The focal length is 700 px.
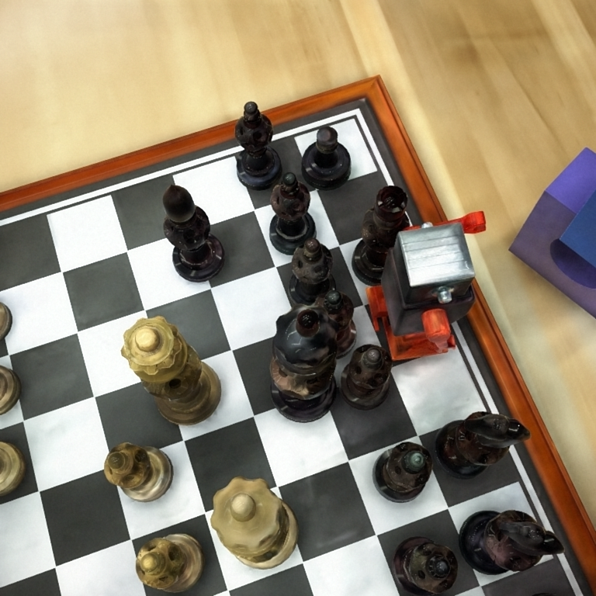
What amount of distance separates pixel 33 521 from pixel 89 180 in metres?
0.20

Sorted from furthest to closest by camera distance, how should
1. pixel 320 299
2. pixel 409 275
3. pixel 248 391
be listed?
pixel 248 391 → pixel 320 299 → pixel 409 275

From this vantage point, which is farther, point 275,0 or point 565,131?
point 275,0

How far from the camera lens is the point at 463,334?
393mm

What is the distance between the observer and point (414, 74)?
18.83 inches

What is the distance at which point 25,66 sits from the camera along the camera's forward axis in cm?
48.8

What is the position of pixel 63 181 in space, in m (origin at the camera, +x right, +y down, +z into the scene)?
(-0.145, -0.072, 0.432)

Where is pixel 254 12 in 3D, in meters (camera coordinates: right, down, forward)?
(-0.031, -0.205, 0.500)

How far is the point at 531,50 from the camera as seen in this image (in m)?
0.48

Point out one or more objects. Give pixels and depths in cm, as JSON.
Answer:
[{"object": "tan pawn", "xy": [134, 466], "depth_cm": 32.1}, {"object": "tan queen", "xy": [150, 345], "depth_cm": 28.5}, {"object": "black knight", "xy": [519, 532], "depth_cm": 28.2}, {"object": "black pawn", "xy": [283, 227], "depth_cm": 40.0}, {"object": "black bishop", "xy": [192, 256], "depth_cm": 39.4}]

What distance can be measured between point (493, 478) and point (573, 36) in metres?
0.32

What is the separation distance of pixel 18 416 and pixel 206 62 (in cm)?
26.7

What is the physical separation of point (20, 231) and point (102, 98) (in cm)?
11.7

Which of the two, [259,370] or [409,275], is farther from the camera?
[259,370]

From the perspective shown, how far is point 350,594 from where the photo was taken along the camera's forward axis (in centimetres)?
34.8

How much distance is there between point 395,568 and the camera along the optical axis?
343mm

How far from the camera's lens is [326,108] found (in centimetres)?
44.5

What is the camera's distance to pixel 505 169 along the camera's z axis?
451mm
